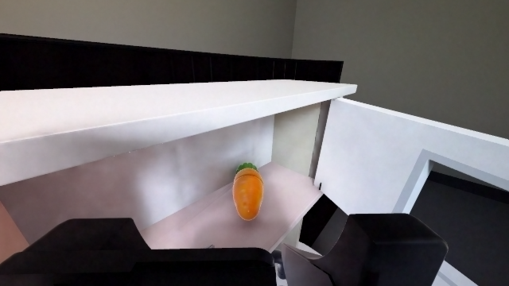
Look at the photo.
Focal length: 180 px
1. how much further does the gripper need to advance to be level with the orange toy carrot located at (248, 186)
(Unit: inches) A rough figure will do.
Approximately 2 in.
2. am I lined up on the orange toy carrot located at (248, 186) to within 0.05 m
Yes.
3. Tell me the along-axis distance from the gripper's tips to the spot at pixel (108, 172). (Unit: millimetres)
Approximately 20 mm.
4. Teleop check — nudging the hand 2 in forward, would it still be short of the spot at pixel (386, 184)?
No.
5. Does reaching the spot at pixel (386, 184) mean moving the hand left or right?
Right.
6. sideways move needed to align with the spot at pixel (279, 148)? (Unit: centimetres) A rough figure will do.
Right: 5 cm.
